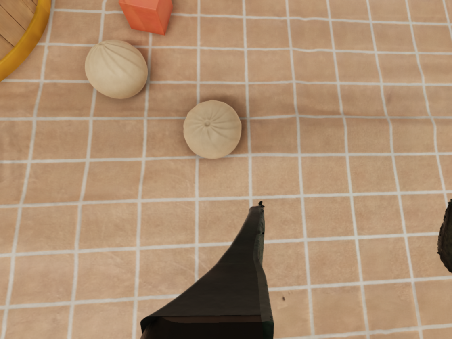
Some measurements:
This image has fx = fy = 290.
**open gripper how much for the bun at 211,135, in centimetres? Round it. Answer in a sentence.**
That'd be about 5 cm.

**From this vantage point, how far off is the bun at 211,135, in centimetres? Round it. Tell me briefly.**
About 24 cm from the camera.

